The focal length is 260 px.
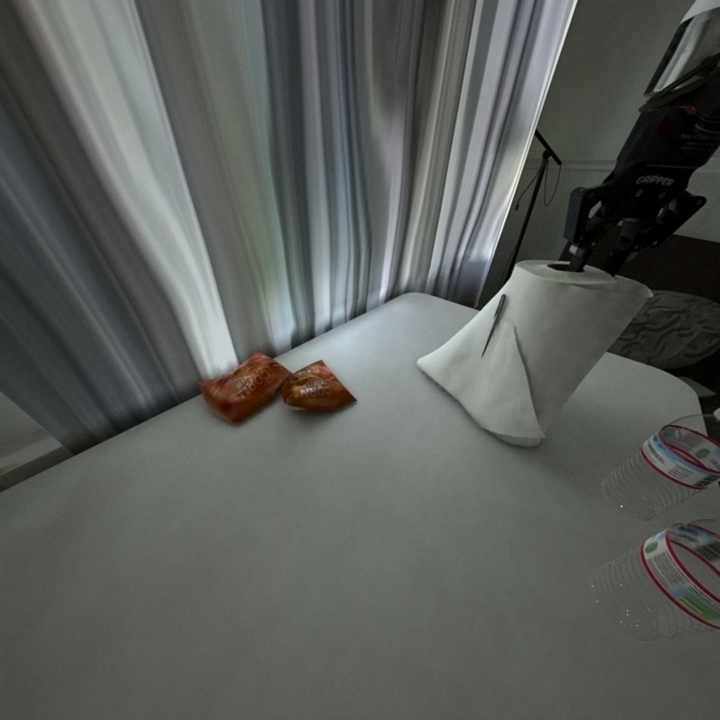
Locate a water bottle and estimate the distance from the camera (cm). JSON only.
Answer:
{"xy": [629, 490], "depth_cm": 35.1}

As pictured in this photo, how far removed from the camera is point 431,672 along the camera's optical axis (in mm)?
252

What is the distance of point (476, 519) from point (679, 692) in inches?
8.06

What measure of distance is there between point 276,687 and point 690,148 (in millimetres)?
646

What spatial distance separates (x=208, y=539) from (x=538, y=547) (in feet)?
1.413

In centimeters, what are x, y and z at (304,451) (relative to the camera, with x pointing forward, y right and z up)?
(44.1, -9.5, -15.7)

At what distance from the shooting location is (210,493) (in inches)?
15.02

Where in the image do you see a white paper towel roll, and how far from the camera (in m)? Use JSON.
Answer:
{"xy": [508, 381], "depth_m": 0.413}

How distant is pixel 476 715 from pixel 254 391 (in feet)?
1.633

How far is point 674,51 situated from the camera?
0.238 meters

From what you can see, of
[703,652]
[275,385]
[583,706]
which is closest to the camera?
[583,706]

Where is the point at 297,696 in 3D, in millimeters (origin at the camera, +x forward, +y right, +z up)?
(239, -58, -311)

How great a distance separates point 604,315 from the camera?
31.6 centimetres

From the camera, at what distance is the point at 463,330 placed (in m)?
0.517

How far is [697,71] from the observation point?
16.2 cm

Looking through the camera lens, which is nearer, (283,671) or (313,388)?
(283,671)

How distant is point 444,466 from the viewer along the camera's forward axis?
42.6 centimetres

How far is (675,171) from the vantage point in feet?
0.919

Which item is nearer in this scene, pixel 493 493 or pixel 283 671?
pixel 283 671
